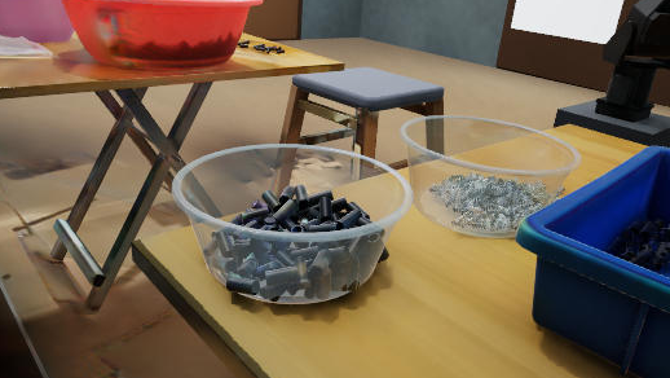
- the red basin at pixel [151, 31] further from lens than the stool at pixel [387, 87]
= No
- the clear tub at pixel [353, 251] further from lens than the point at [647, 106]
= No
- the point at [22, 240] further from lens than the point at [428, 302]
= Yes
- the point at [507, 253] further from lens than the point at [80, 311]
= No
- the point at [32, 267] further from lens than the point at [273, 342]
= Yes
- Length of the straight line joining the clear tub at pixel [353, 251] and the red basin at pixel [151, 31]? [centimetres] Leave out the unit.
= 62.8
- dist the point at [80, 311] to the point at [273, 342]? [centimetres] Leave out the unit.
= 94.2
